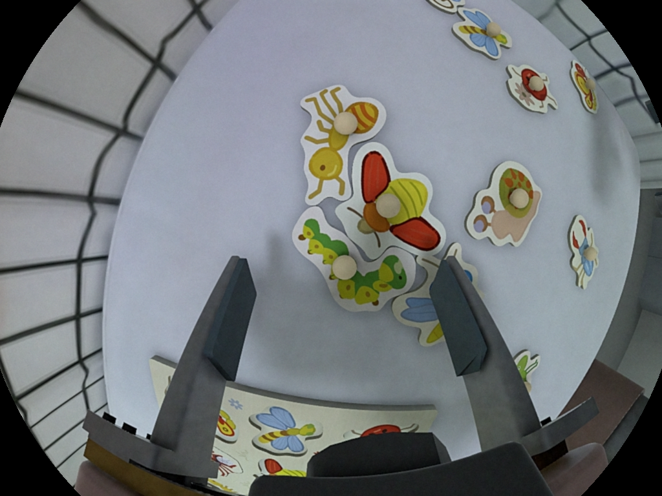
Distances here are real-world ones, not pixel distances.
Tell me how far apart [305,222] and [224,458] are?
22.3 centimetres

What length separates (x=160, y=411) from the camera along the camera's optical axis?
0.134ft

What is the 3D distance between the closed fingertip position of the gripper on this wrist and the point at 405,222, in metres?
0.053

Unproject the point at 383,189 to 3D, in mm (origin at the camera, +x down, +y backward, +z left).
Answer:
(-31, -126, -28)

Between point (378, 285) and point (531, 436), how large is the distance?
0.348 ft

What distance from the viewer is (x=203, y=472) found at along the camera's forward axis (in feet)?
0.134

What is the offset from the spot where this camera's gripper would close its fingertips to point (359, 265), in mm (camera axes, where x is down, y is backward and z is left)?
(-3, -32, -10)

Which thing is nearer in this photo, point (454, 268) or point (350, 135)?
point (454, 268)

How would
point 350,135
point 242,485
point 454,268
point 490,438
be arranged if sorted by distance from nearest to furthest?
1. point 490,438
2. point 454,268
3. point 350,135
4. point 242,485

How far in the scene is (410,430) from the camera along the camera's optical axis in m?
0.144

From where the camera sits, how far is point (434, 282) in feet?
0.322

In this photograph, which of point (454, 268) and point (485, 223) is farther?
point (485, 223)

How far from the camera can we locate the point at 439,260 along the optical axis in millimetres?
130

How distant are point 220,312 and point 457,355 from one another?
8.2 cm

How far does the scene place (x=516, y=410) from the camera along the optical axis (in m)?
0.040

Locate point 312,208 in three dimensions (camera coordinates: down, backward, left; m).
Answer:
(-0.021, -0.127, 0.010)

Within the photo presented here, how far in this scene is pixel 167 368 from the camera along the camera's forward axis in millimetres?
136

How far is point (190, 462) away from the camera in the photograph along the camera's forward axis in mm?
37

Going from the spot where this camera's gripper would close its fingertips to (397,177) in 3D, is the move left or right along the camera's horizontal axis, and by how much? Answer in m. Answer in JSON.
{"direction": "right", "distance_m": 0.031}

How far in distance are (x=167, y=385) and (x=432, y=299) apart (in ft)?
0.644

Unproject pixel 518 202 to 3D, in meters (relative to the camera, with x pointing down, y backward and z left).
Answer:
(-0.028, -0.116, -0.114)

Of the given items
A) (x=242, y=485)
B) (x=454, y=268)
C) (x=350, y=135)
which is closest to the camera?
(x=454, y=268)

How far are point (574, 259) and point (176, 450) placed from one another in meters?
0.261

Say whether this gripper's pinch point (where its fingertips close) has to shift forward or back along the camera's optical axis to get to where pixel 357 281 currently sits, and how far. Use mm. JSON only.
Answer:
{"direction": "forward", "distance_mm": 33}

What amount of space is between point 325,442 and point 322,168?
18.9 centimetres

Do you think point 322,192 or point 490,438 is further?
point 322,192

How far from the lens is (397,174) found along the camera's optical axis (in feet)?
0.410
